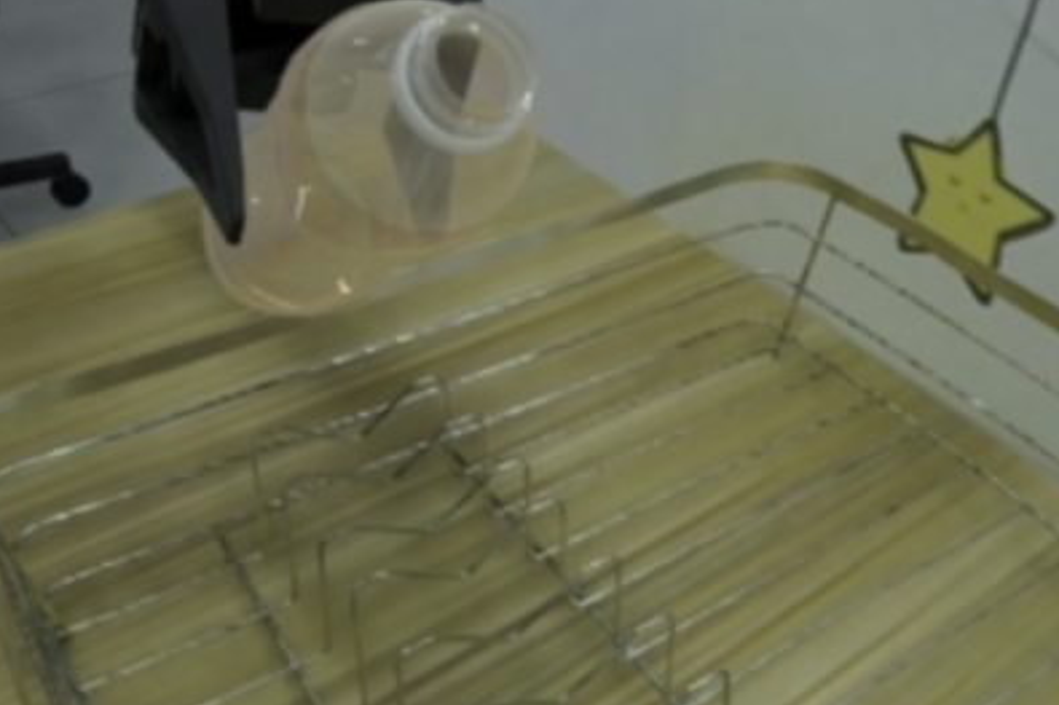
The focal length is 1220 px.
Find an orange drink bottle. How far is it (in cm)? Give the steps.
Location: (390, 89)
Edges: (312, 37), (425, 254)
Size in the image = √((425 - 312)² + (254 - 37)²) = 245 px
Actual size ≈ 5.8 cm
Depth = focal length × actual size / size in the image = 1220 × 5.8 / 245 = 28.9 cm
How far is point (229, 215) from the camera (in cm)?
35.4
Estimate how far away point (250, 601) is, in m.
0.486
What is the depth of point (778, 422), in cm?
60.9
